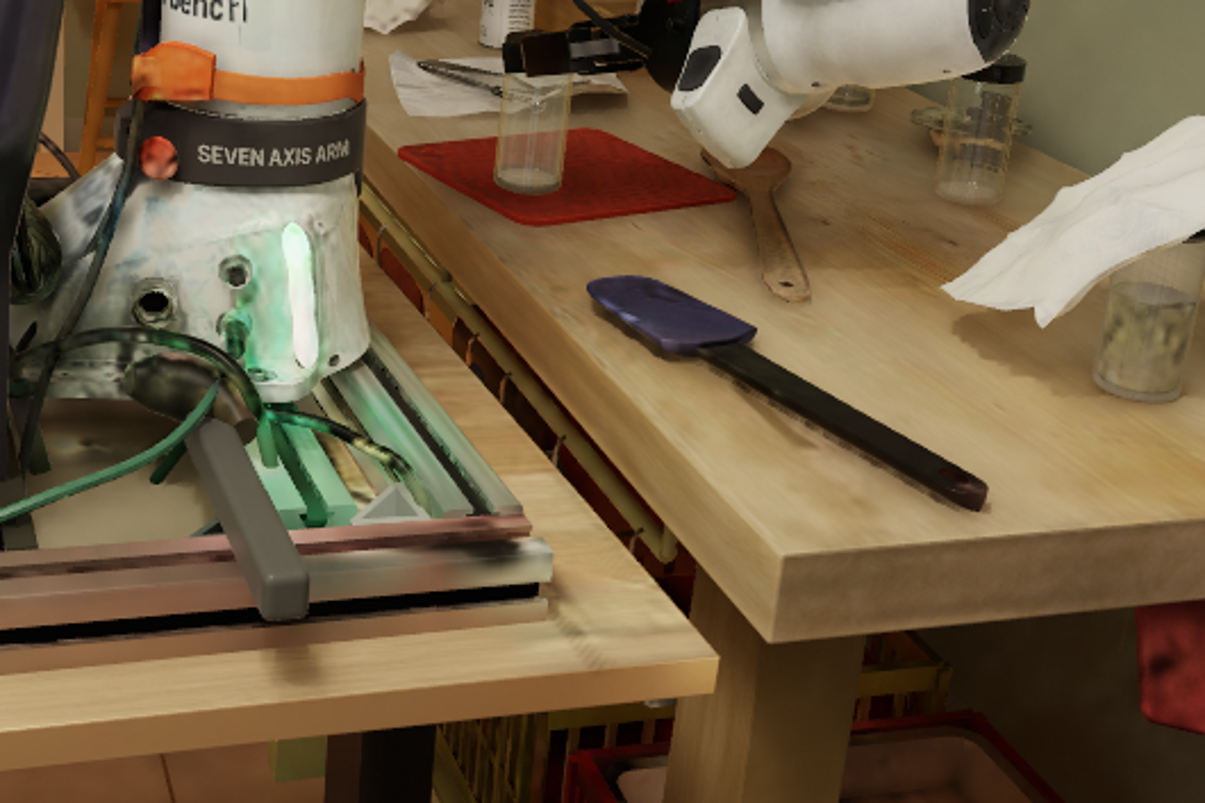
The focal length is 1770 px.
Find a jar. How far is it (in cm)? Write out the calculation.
Location: (524, 137)
Edge pixels: (497, 128), (565, 135)
Span in pixels = √((565 - 497)² + (135 - 128)²) = 68 px
Real span ≈ 4.7 cm
Distance from the camera = focal length · real span / span in pixels = 1770 · 4.7 / 68 = 122.3 cm
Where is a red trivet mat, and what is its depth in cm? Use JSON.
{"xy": [619, 164], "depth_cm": 132.6}
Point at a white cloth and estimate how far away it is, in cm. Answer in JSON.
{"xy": [1142, 205], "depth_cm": 93.1}
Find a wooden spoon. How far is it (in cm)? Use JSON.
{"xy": [778, 242], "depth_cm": 116.7}
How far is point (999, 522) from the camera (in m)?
0.819
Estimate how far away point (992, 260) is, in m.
1.020
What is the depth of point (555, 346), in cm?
103.5
